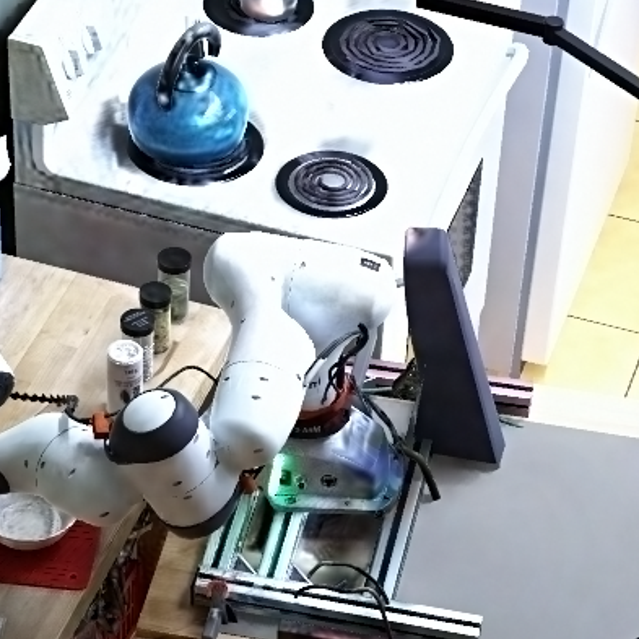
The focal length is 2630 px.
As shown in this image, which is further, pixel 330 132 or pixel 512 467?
pixel 330 132

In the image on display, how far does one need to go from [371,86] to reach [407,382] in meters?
0.851

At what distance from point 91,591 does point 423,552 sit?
0.462 meters

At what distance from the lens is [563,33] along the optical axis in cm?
377.1

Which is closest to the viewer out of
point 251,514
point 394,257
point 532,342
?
point 251,514

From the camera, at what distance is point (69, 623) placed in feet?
11.255

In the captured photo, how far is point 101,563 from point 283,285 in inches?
17.97

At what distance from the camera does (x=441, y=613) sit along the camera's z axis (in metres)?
3.469

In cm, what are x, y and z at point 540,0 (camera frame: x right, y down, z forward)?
(39.0, -56.2, 465.5)

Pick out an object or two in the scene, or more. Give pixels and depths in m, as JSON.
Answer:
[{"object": "blue kettle", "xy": [176, 122], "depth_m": 4.107}]

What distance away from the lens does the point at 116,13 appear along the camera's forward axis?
4208 mm

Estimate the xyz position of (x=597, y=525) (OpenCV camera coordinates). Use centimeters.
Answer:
(38.6, 28.7, 365.4)

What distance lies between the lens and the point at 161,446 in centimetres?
319.9

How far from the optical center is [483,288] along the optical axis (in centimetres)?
495.9

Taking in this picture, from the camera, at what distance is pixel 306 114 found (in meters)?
4.298

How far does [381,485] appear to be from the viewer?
3.622 meters

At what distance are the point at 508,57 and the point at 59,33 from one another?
936 mm

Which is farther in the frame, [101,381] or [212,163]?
[212,163]
